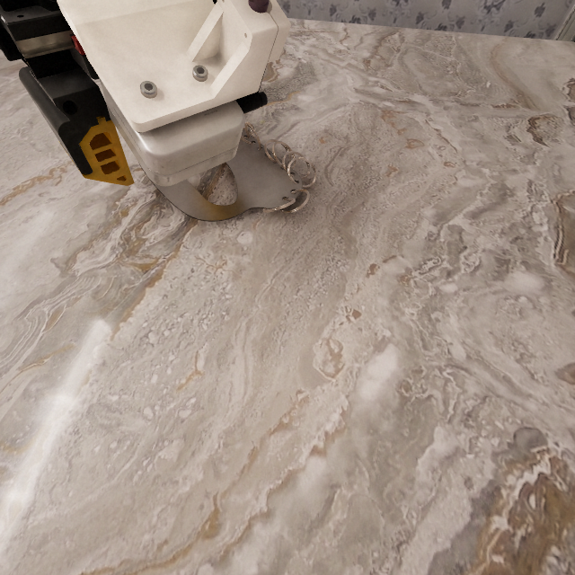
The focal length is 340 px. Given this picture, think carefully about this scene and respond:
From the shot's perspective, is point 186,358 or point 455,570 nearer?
point 455,570

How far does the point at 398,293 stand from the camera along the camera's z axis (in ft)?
0.64

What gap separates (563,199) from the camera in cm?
24.1

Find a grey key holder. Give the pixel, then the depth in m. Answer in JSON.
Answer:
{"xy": [254, 168], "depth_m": 0.245}

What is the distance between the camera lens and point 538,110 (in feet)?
1.01

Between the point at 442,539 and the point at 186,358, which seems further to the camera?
the point at 186,358

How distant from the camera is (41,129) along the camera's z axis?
0.27 meters

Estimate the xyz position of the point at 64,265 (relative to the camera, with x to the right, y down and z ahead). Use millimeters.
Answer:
(-133, -13, 200)

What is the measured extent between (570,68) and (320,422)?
1.475 feet

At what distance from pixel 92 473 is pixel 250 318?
96 millimetres

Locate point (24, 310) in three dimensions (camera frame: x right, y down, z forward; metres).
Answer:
(-0.143, 0.012, 0.183)

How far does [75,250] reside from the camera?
0.679ft

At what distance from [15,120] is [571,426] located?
0.43 m

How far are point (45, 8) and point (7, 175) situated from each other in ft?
0.49

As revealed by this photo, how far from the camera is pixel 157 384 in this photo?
0.16m

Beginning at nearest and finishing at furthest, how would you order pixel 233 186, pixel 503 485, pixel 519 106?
1. pixel 503 485
2. pixel 233 186
3. pixel 519 106

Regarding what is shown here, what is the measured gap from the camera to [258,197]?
22.9 centimetres

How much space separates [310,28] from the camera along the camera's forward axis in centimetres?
39.5
